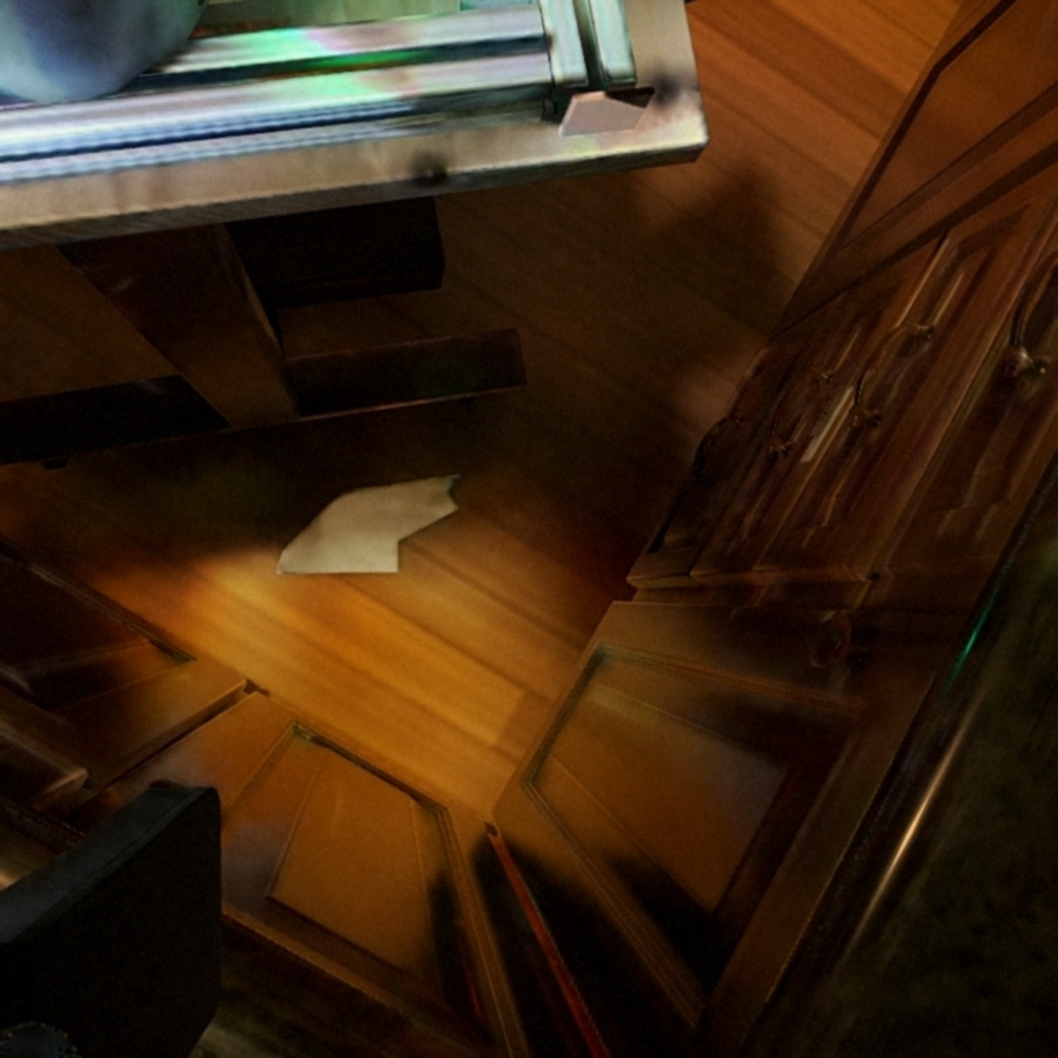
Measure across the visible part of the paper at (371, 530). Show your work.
Actual size ≈ 10.7 cm
Edge pixels: (365, 487), (377, 571)
Size in the image = √((377 − 365)² + (571 − 487)²) = 85 px
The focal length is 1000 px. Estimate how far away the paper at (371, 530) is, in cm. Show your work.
Depth = focal length × actual size ÷ size in the image = 1000 × 10.7 ÷ 85 = 125.9 cm
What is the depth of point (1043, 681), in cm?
39.7
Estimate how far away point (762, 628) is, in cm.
69.7
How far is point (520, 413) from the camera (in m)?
1.31
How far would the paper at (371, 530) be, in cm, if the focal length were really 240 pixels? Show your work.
Depth = focal length × actual size ÷ size in the image = 240 × 10.7 ÷ 85 = 30.2 cm
